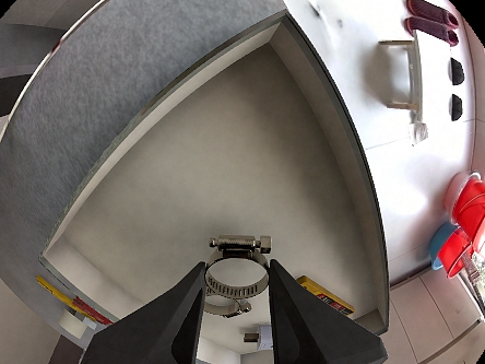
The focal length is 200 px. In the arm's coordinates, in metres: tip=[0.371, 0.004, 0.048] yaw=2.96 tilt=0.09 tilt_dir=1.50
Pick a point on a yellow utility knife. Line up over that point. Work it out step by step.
Yellow utility knife: pixel (58, 294)
Spot straight below the gripper: (237, 245)
Offset right in the image: about -0.258 m
Offset up in the image: about -0.127 m
Image right, in the arm's axes = (cos(yaw), sin(yaw)) = (cos(2.96), sin(2.96)) = (-0.984, 0.181)
Image up, in the arm's axes = (-sin(yaw), cos(yaw)) = (-0.181, -0.984)
Move = offset right * image right + offset up * image up = -0.258 * (-0.984, 0.181) + (-0.127) * (-0.181, -0.984) = (0.277, 0.078) m
Goal = tip + move = (0.371, 0.004) + (0.277, 0.078) = (0.648, 0.082) m
Length of the move = sqrt(0.277^2 + 0.078^2) = 0.288 m
Lined up already (within 0.02 m)? 0.288 >= 0.02, so no
